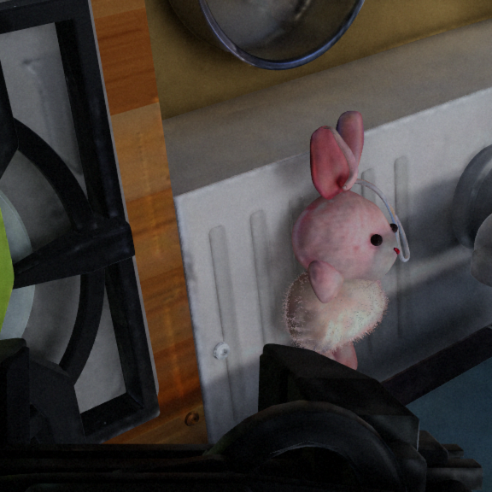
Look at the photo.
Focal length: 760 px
My fingers reach the pink plush bunny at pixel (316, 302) once I move 6.2 cm to the right, 0.1 cm up and 11.3 cm forward.
